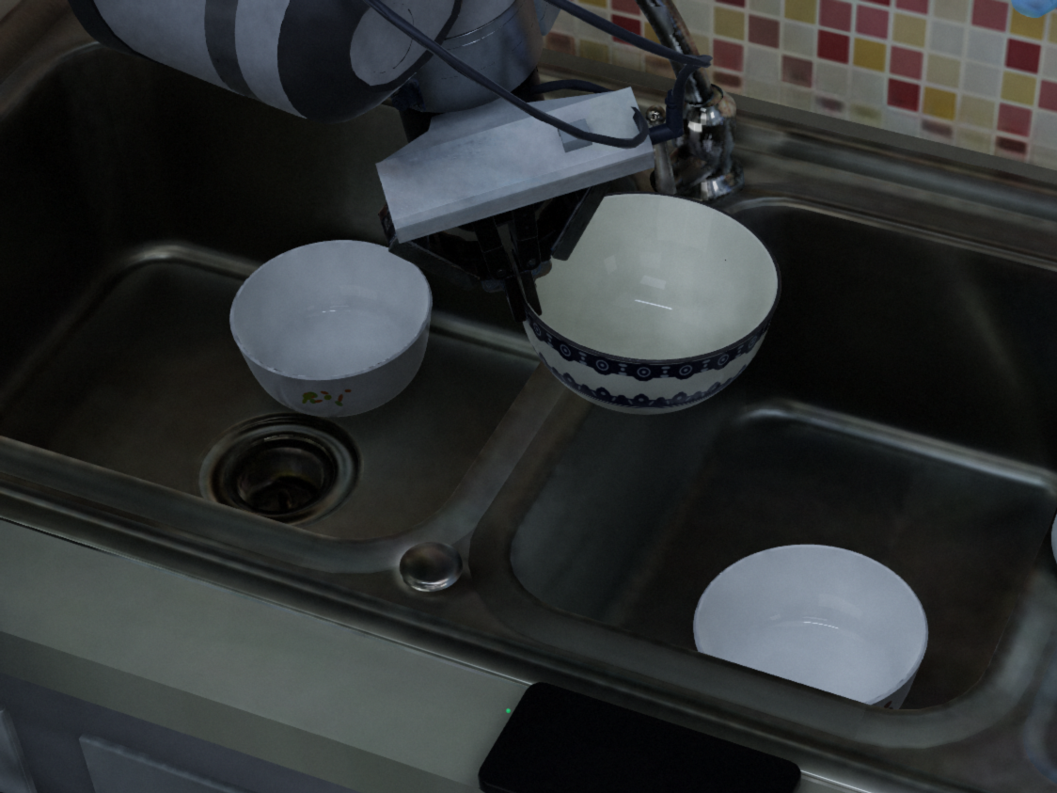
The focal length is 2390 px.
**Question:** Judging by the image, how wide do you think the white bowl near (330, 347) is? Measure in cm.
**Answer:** 14

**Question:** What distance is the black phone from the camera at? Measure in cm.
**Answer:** 123

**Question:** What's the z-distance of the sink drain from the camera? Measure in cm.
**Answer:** 171

